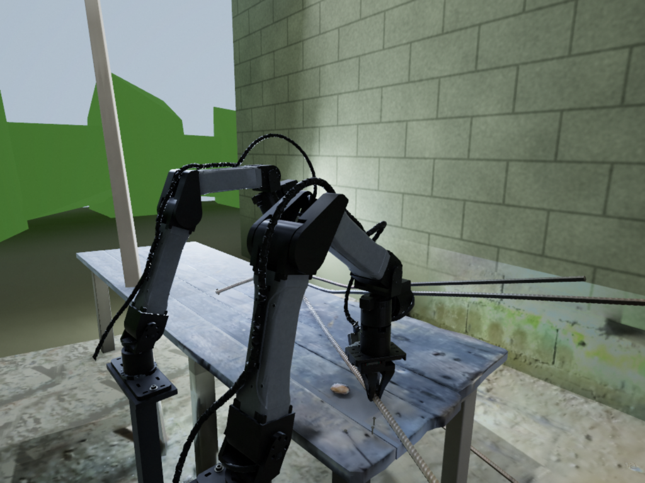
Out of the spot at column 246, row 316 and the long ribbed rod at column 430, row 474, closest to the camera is the long ribbed rod at column 430, row 474.
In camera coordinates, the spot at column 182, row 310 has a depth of 1.3 m.
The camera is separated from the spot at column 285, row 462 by 1.4 m.
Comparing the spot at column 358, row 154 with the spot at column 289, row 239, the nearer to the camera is the spot at column 289, row 239.
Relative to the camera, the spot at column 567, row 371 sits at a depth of 1.7 m.
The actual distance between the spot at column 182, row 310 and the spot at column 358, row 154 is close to 1.6 m.
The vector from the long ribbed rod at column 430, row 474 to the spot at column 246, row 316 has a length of 0.8 m.
